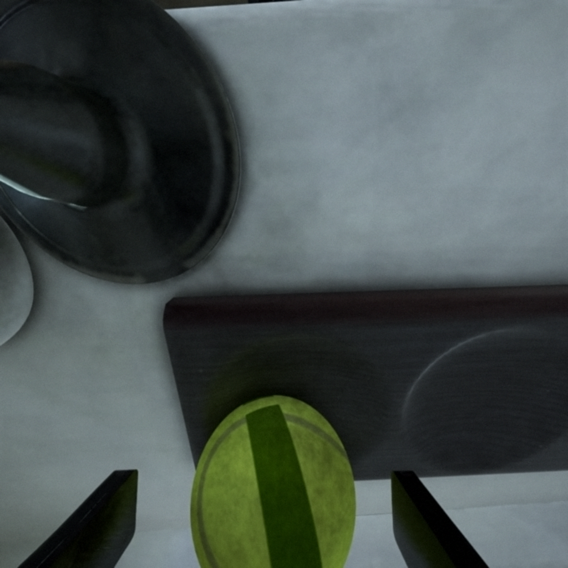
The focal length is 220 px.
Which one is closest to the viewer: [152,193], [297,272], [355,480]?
[152,193]

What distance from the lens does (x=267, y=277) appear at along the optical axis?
0.10 meters

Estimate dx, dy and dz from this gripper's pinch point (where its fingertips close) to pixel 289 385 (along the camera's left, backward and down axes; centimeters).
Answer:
(-0.9, -3.0, -1.9)

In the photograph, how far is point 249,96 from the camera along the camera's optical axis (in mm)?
78

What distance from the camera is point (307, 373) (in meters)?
0.11

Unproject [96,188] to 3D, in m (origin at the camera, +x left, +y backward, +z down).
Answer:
(0.054, -0.063, -0.027)

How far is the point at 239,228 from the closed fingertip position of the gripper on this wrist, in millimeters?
97

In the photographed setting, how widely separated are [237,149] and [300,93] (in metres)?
0.03

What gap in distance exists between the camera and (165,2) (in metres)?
0.95

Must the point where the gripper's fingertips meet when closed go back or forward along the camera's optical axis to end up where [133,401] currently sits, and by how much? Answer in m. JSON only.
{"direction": "forward", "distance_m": 0.035}

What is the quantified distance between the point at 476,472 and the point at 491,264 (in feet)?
0.38

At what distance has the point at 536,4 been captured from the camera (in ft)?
0.24

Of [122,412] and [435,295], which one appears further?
[122,412]

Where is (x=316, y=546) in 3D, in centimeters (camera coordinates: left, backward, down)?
(-0.9, -6.4, 7.6)

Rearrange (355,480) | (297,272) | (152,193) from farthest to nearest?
(355,480)
(297,272)
(152,193)

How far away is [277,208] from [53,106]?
2.55 inches

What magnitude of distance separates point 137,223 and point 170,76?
0.05 metres

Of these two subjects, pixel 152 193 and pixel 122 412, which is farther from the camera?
pixel 122 412

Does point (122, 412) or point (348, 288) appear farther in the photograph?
point (122, 412)

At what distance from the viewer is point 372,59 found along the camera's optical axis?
0.08 metres

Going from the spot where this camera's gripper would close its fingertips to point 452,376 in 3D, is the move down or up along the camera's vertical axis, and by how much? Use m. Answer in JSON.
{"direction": "up", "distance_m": 0.024}

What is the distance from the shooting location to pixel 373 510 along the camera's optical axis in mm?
158

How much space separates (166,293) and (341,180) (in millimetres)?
90

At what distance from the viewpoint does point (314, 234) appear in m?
0.09

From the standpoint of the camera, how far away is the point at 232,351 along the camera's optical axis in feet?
0.31

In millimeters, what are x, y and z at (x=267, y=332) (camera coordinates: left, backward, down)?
(7, -91, 20)

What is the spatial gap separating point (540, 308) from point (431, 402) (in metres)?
0.07
